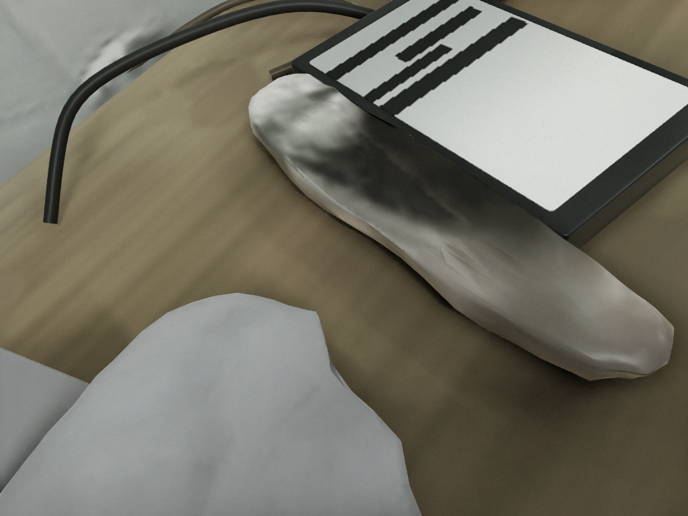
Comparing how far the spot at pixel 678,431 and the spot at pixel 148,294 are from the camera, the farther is the spot at pixel 148,294.
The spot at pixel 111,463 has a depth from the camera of 0.083 m.
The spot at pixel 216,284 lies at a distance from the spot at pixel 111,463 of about 0.110 m.
